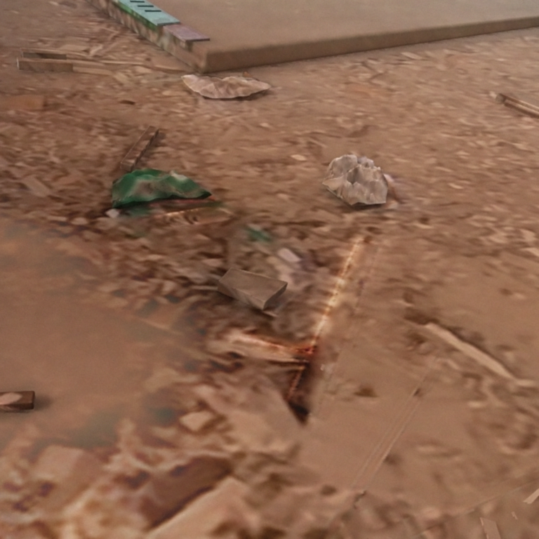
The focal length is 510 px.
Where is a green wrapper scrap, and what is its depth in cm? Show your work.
Location: (180, 188)
Endpoints: (112, 191), (193, 181)
Apparent size = √((193 − 112)² + (191 − 181)²) = 82 px
Actual size ≈ 6.1 cm
Depth = focal length × actual size / apparent size = 510 × 6.1 / 82 = 37.9 cm
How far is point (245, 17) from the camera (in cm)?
67.7
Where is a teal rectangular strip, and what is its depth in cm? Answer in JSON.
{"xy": [159, 17], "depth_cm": 59.0}
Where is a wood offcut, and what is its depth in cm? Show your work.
Location: (239, 285)
Endpoints: (218, 281), (277, 296)
Apparent size = √((277 − 218)² + (296 − 281)²) = 61 px
Actual size ≈ 3.9 cm
Depth = focal length × actual size / apparent size = 510 × 3.9 / 61 = 32.6 cm
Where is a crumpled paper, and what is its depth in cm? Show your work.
Location: (353, 185)
Endpoints: (323, 180), (386, 180)
Apparent size = 386 − 323 = 63 px
Actual size ≈ 5.4 cm
Depth = focal length × actual size / apparent size = 510 × 5.4 / 63 = 43.7 cm
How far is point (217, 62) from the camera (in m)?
0.57
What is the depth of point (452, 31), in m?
0.94
